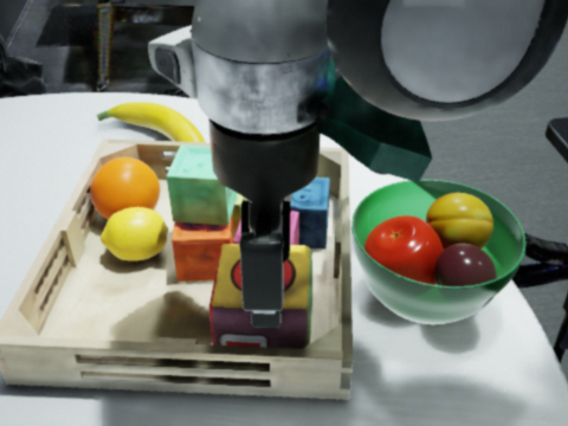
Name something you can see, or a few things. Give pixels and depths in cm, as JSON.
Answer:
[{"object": "yellow lemon", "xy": [126, 225], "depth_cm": 60.9}, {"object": "banana", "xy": [133, 111], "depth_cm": 83.1}]

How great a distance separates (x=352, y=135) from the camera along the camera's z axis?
15.09 inches

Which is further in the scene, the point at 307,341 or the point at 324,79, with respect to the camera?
the point at 307,341

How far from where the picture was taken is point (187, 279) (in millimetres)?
617

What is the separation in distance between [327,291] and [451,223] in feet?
0.44

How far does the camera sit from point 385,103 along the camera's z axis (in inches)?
11.17

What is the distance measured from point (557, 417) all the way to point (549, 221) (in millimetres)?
1485

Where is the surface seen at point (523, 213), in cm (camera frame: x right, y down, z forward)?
(73.1, 0.2, 189.3)

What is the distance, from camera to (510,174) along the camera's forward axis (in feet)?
6.75

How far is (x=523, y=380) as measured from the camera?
53.0 centimetres

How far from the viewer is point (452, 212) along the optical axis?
0.56 metres

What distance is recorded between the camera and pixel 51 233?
600 millimetres

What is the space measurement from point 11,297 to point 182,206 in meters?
0.18

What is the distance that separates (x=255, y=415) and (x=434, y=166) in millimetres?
1698

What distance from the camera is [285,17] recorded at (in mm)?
341

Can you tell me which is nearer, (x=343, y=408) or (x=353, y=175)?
(x=343, y=408)

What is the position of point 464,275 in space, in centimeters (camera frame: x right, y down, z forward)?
(14.9, 5.1, 51.5)

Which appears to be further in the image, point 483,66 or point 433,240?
point 433,240
